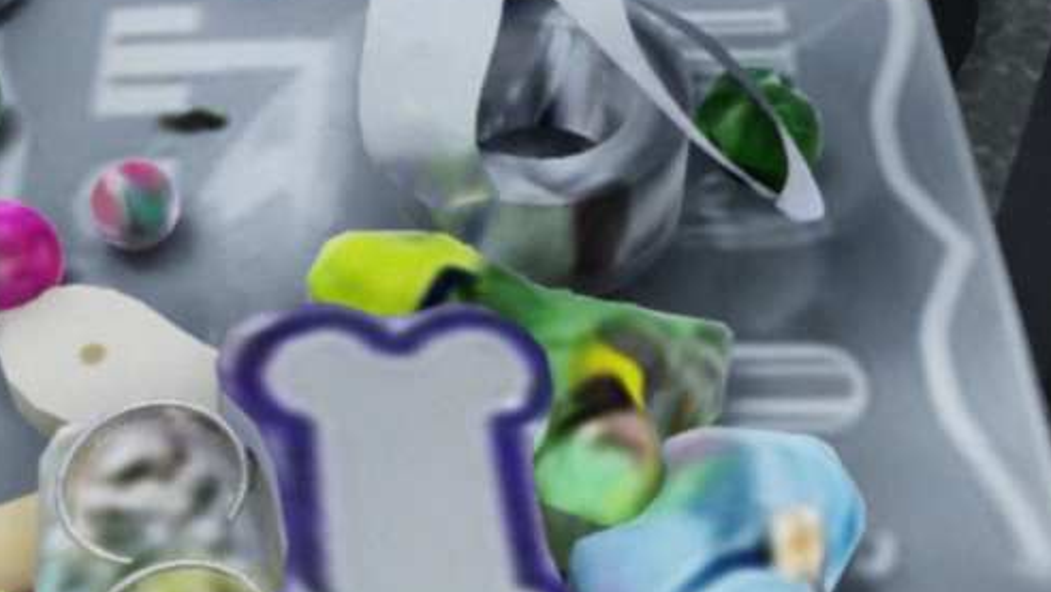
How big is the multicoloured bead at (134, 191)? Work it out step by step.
Real span ≈ 1.2 cm
Opposite edges: (134, 160), (134, 249)
Span in the image = 249 - 160 = 89 px
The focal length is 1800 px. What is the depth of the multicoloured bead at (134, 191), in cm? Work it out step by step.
Depth = focal length * real span / span in the image = 1800 * 1.2 / 89 = 24.3 cm
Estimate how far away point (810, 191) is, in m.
0.229
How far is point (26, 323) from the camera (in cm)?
22.8
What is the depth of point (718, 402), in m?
0.224
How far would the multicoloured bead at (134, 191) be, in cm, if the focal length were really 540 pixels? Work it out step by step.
Depth = focal length * real span / span in the image = 540 * 1.2 / 89 = 7.3 cm
